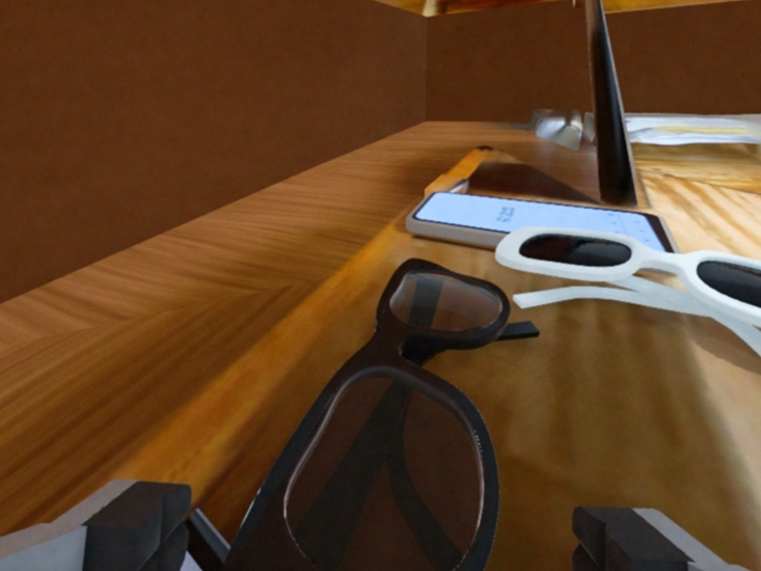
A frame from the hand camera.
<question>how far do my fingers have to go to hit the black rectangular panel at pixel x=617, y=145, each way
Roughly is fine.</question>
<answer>21 cm to the right / 18 cm up / 24 cm forward</answer>
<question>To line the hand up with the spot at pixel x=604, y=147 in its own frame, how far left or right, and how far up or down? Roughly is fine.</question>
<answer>20 cm to the right / 18 cm up</answer>
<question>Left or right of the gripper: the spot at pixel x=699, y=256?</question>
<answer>right</answer>
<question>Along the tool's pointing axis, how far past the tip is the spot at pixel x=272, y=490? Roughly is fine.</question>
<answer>around 2 cm</answer>
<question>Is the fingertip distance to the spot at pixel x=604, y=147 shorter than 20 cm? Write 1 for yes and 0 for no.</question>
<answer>0</answer>
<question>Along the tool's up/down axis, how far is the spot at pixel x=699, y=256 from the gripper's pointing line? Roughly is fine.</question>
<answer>7 cm up</answer>
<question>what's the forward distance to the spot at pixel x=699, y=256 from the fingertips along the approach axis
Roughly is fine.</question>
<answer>around 10 cm</answer>
